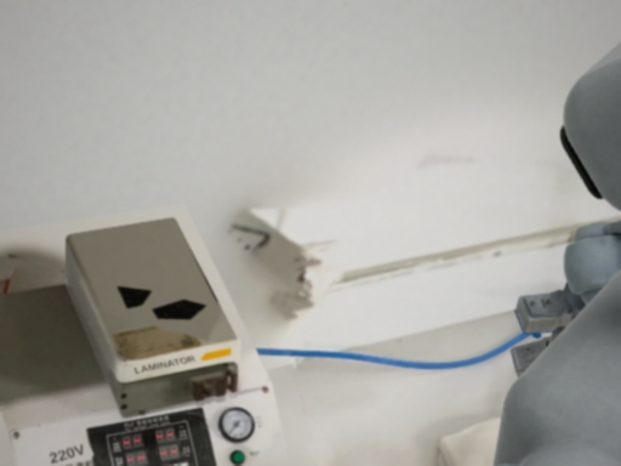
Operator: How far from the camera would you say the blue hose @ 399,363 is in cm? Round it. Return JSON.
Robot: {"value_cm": 266}
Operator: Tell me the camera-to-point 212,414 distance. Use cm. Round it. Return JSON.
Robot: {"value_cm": 209}
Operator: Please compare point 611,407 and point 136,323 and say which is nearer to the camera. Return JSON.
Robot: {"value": "point 611,407"}
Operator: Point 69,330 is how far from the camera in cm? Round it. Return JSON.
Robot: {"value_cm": 217}
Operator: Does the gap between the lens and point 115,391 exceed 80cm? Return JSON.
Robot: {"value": true}
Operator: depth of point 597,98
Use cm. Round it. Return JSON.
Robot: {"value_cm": 138}
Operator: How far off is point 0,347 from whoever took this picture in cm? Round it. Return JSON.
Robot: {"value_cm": 214}
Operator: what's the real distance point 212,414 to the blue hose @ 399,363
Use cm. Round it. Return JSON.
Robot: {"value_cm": 61}
